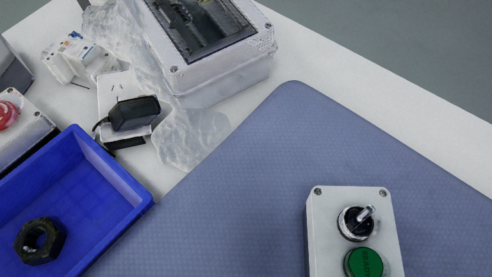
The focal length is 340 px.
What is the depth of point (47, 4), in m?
0.607
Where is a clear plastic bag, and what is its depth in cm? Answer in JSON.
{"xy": [196, 138], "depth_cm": 43.7}
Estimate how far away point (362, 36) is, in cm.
151.3
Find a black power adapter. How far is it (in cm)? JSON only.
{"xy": [126, 118], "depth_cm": 41.1}
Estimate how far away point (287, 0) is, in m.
1.643
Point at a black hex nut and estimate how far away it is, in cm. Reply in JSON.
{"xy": [56, 233], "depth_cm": 38.6}
